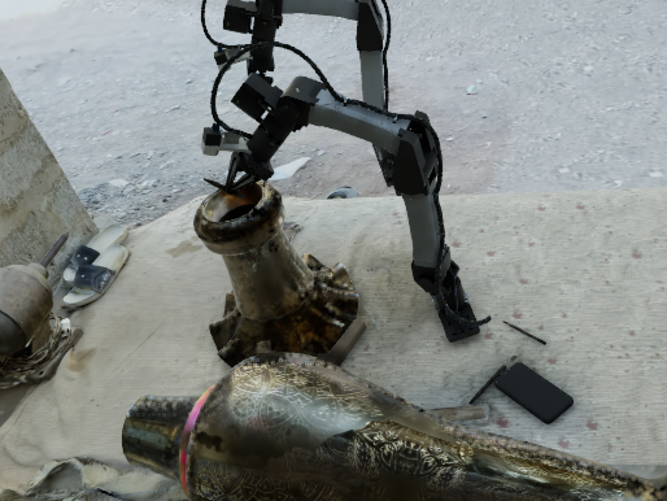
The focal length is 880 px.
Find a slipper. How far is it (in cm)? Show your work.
Location: (117, 232)
Edge pixels: (63, 274), (122, 225)
Size in pixels = √((122 − 63)² + (274 − 225)²) = 77 px
Actual size ≈ 21.9 cm
Distance from the camera = focal length × actual size ÷ size in pixels = 880 × 21.9 ÷ 77 = 250.3 cm
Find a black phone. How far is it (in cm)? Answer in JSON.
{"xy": [536, 392], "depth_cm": 165.5}
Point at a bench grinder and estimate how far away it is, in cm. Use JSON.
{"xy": [22, 327], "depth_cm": 203.3}
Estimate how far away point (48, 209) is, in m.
2.37
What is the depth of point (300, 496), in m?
1.34
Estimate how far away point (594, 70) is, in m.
3.18
